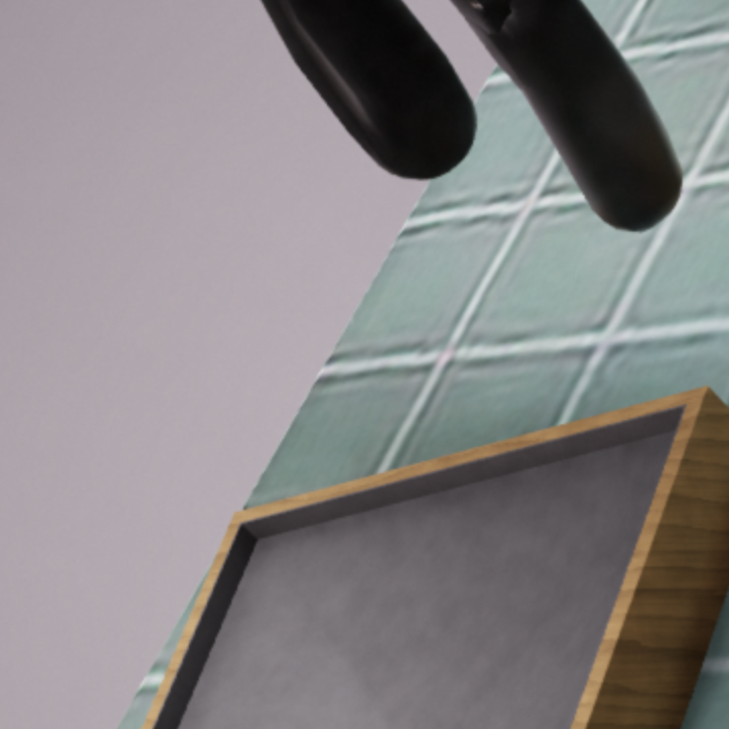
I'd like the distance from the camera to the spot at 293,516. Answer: Approximately 83.3 cm.
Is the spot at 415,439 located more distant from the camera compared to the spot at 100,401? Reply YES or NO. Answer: NO.
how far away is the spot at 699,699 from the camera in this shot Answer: Approximately 74.2 cm.
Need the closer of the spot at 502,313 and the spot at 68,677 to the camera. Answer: The spot at 502,313.
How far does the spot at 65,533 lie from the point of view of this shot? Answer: Approximately 252.1 cm.
